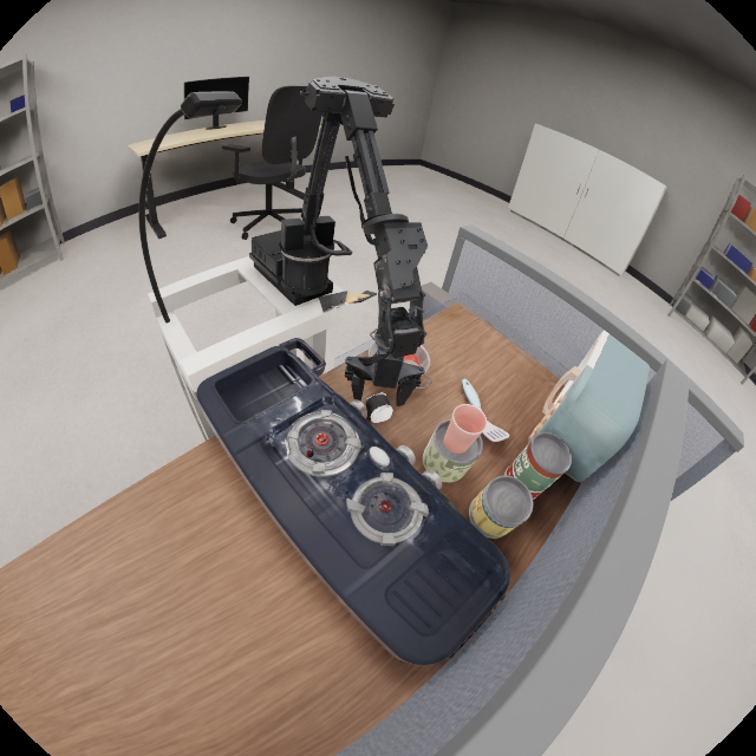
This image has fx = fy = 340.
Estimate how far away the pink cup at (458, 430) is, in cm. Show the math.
Actual size ≈ 6.1 cm
Endpoints: (445, 446), (479, 408)
Size in pixels = sqrt((479 - 445)^2 + (446 - 408)^2) = 51 px
Depth = focal length * actual size / size in pixels = 340 * 6.1 / 51 = 40.7 cm
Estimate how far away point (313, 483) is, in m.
0.358
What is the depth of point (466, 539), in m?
0.332
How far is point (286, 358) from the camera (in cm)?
49.6
